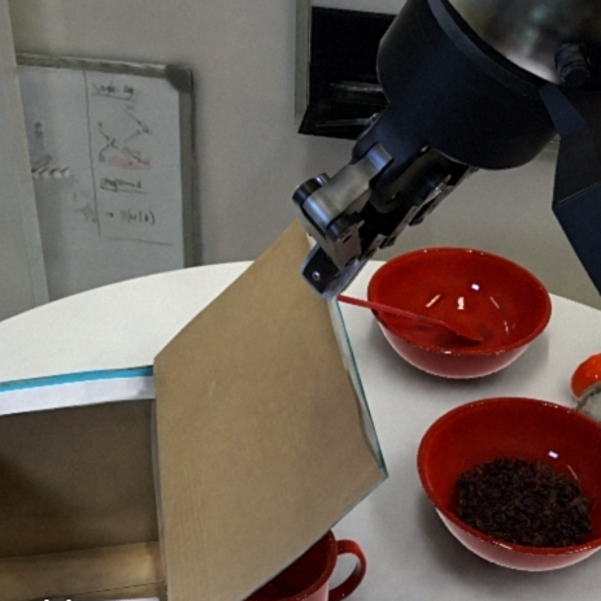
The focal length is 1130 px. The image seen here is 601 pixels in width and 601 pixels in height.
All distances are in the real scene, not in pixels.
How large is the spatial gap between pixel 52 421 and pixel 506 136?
442 mm

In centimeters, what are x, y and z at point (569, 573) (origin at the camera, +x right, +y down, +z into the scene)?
(19.4, 19.7, 80.5)

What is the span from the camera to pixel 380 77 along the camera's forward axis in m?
0.416

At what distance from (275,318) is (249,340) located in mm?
22

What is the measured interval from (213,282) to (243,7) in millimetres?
752

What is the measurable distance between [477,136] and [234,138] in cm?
147.3

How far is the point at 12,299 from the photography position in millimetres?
1832

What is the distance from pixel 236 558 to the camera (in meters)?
0.554

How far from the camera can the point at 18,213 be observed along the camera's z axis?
1724 mm

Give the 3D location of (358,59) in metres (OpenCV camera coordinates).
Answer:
(0.088, -0.363, 1.700)

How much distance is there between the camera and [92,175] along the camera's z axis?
6.257 ft

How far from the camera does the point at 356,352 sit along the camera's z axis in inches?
39.78

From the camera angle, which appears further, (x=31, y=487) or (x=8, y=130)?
(x=8, y=130)

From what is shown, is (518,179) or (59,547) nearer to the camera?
(59,547)

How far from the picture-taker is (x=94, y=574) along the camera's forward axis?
2.612ft

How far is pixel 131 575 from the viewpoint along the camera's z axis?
0.795 meters

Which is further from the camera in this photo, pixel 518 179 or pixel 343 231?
pixel 518 179
